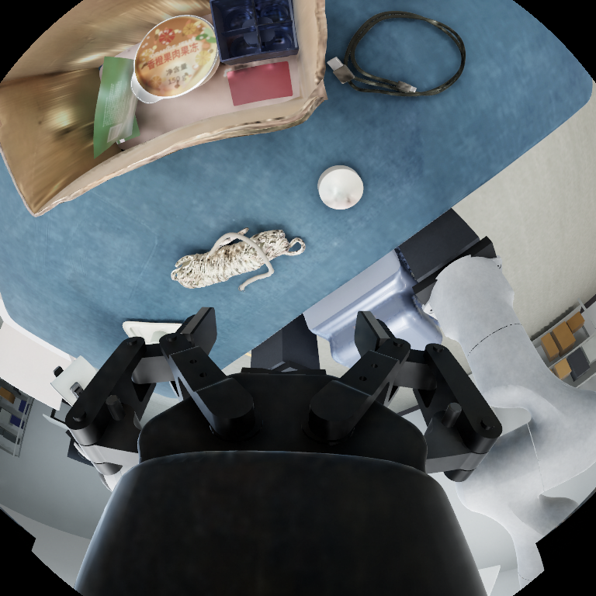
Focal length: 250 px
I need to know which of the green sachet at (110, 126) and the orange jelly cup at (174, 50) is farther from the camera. The green sachet.
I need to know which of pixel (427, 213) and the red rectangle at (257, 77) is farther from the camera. Pixel (427, 213).
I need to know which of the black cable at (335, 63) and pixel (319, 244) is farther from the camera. Pixel (319, 244).
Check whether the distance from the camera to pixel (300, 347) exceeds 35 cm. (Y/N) Y.
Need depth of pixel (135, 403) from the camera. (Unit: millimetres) 80 mm.
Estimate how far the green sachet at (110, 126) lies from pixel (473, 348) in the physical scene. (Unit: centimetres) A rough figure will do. 51 cm.
